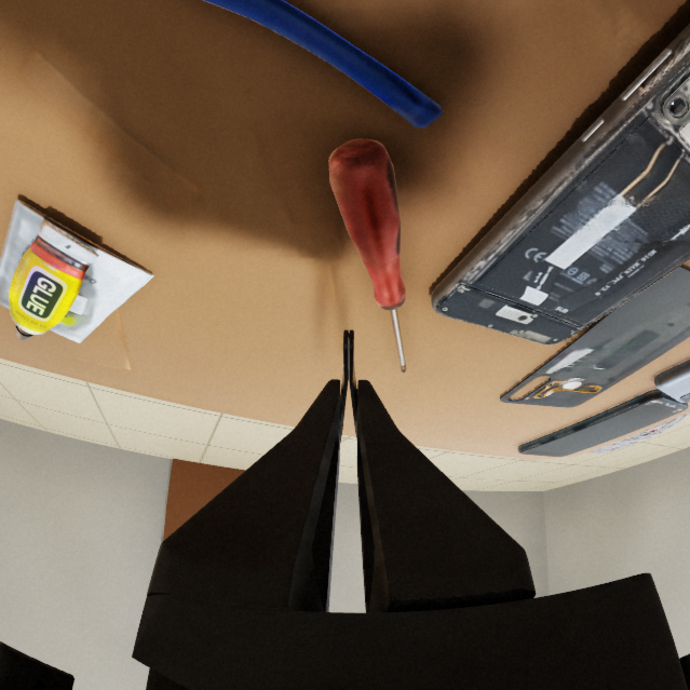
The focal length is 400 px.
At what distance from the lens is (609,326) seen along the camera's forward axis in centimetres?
16.4

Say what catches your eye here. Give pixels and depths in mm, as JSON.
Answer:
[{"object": "dark grey phone back cover", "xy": [677, 318], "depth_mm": 151}, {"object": "black opened smartphone", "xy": [626, 216], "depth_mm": 99}, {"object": "red handled screwdriver", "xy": [365, 179], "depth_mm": 92}, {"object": "black phone", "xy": [617, 417], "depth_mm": 266}, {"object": "yellow glue tube", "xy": [42, 279], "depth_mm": 135}]

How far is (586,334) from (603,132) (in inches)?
4.75

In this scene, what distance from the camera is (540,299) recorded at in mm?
143

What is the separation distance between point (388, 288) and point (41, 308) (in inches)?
6.24

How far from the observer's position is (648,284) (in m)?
0.126

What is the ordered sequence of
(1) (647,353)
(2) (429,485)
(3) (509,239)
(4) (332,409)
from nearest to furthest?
(2) (429,485) → (4) (332,409) → (3) (509,239) → (1) (647,353)

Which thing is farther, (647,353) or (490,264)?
(647,353)

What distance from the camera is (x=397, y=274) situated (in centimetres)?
13.4

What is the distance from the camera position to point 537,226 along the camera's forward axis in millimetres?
110

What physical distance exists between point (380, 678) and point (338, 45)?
108 millimetres

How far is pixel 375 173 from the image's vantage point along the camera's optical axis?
0.299ft

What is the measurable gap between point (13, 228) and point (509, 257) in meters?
0.188

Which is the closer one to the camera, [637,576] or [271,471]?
[637,576]

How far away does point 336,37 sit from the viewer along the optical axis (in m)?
0.069

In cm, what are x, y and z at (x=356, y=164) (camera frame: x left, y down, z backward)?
(-0.2, -4.3, -8.9)

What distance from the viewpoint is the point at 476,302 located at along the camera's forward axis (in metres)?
0.148

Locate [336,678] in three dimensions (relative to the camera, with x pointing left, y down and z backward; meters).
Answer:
(0.002, 0.037, -0.033)
